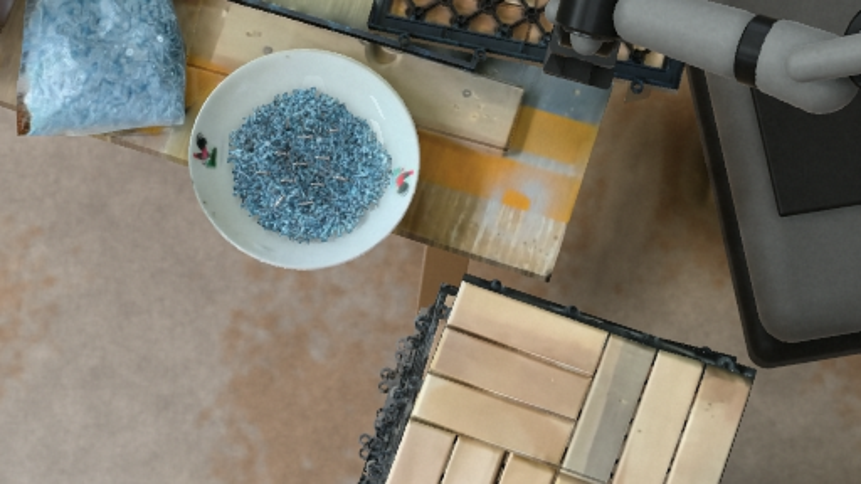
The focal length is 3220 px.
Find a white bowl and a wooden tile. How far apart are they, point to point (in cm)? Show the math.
White bowl: at (206, 163), depth ~ 312.0 cm
Wooden tile: at (515, 378), depth ~ 304.1 cm
Difference in the image plane ~ 36.2 cm
Depth difference = 312.0 - 304.1 = 7.9 cm
Straight-line distance = sqrt(difference in the image plane**2 + depth difference**2) = sqrt(36.2**2 + 7.9**2) = 37.1 cm
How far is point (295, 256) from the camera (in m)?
3.095
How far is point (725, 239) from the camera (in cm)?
388.2
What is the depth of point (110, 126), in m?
3.139
